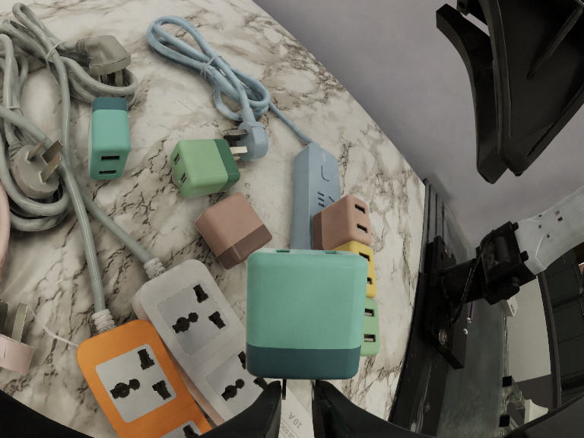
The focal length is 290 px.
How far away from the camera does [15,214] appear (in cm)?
12.5

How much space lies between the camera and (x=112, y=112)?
0.511 ft

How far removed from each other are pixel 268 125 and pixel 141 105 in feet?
0.479

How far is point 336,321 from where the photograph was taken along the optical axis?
9.0 centimetres

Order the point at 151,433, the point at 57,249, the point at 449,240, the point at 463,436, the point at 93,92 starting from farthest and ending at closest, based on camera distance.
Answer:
1. the point at 449,240
2. the point at 463,436
3. the point at 93,92
4. the point at 57,249
5. the point at 151,433

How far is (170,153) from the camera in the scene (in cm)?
22.3

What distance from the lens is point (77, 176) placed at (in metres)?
0.164

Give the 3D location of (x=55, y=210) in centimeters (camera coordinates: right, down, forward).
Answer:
(-13.6, -0.5, 12.7)

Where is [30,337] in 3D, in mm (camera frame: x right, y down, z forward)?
(-153, 69, 108)

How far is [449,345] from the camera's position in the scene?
0.342 metres

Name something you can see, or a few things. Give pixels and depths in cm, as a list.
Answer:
- brown plug [242, 236]: 20.4 cm
- teal plug [284, 295]: 9.0 cm
- green plug [206, 175]: 20.5 cm
- orange power strip [122, 371]: 11.5 cm
- blue power strip [311, 163]: 29.0 cm

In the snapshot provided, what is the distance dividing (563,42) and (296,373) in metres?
0.172

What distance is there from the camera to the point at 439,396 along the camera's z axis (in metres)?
0.322

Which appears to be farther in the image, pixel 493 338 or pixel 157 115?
pixel 493 338

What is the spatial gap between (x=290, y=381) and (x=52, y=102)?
11.86 inches

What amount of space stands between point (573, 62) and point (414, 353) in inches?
13.85

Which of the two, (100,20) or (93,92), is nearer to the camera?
(93,92)

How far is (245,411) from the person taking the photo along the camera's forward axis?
6.7 centimetres
